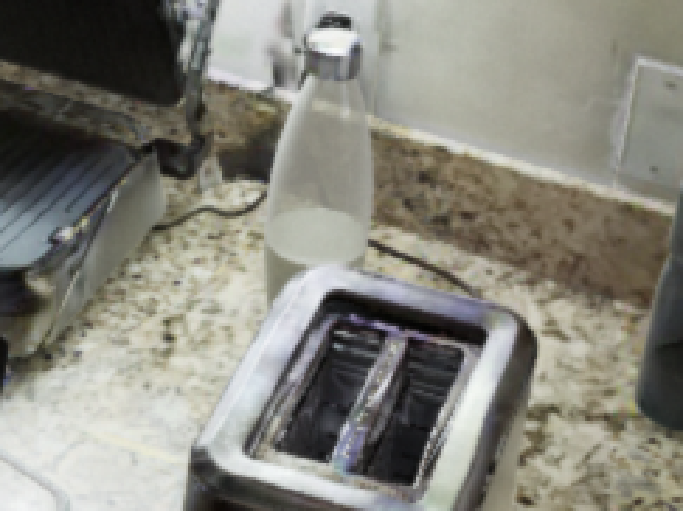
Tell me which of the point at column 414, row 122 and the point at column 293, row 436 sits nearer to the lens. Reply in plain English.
Of the point at column 414, row 122 and the point at column 293, row 436, the camera is closer to the point at column 293, row 436.
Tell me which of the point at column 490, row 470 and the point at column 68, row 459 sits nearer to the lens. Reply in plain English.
Of the point at column 490, row 470 and the point at column 68, row 459, the camera is closer to the point at column 490, row 470.
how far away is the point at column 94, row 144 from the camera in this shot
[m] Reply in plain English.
From where the picture was taken, the point at column 94, row 144 is about 1.68 m away.
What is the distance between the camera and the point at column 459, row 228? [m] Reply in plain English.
The point at column 459, row 228 appears at a camera distance of 1.75 m.
